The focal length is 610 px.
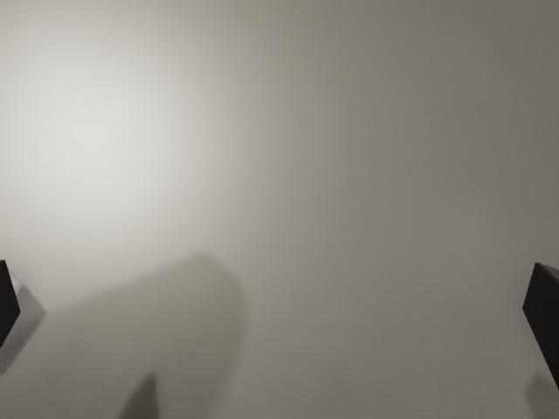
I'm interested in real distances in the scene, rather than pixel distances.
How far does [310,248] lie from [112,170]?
55 mm

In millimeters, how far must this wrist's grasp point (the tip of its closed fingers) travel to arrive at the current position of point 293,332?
42

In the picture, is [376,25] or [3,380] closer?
[3,380]

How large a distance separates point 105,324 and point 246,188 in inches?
1.90

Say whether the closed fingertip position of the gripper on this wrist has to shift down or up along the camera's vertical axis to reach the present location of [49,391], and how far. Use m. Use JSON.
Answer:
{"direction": "down", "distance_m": 0.025}

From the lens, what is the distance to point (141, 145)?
158 millimetres

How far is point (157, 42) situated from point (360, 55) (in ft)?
0.180

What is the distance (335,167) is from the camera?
6.17 inches

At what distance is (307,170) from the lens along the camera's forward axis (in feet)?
0.513

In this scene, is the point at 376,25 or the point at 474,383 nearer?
the point at 474,383

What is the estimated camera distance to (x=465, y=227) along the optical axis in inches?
6.02

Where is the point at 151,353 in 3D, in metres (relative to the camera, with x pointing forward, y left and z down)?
(0.146, 0.031, 0.035)

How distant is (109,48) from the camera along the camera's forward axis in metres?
0.164

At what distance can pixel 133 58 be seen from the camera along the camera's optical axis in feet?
0.537

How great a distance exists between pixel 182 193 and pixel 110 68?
4.0cm

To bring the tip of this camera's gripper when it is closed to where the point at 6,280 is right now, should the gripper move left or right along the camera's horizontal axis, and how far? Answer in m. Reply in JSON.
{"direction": "left", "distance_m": 0.044}

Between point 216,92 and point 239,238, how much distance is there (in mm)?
40

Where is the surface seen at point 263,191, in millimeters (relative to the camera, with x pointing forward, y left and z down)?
(155, 4, -5)

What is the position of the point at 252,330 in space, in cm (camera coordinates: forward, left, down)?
(14.7, 0.6, 2.9)

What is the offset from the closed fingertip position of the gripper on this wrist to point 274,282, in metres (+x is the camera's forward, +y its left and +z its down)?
(0.043, -0.001, 0.000)

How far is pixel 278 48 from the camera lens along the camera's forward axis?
164 mm

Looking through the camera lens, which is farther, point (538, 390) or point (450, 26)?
point (450, 26)

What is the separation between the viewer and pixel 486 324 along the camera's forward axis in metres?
0.148

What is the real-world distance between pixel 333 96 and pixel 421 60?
2.6cm

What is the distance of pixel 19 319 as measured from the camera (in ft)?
0.486
